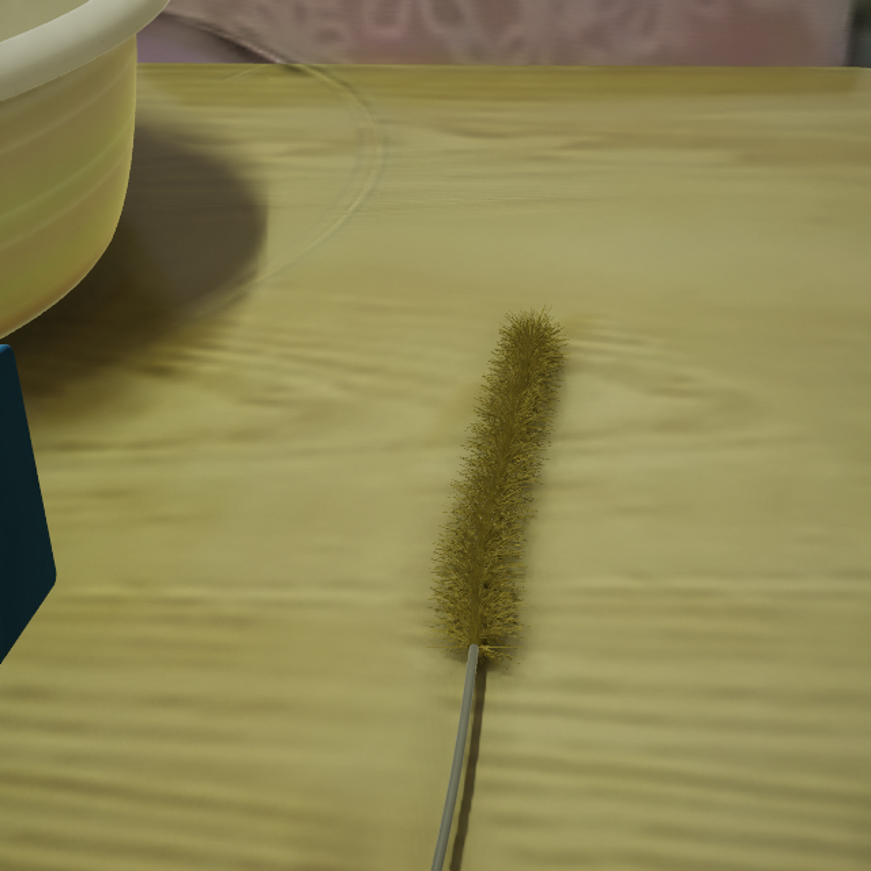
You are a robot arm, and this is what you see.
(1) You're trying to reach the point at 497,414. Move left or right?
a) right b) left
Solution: a
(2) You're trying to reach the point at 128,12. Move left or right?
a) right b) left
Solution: b
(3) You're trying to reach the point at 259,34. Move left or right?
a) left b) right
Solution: a
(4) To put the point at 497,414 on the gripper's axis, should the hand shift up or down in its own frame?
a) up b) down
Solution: b
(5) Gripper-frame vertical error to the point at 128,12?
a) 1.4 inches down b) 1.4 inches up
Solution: b
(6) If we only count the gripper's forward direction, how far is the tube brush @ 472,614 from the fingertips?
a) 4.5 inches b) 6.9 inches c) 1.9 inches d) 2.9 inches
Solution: d
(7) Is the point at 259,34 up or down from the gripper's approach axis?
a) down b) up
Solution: b
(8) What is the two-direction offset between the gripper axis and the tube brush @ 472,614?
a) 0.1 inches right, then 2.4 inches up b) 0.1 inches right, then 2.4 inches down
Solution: b
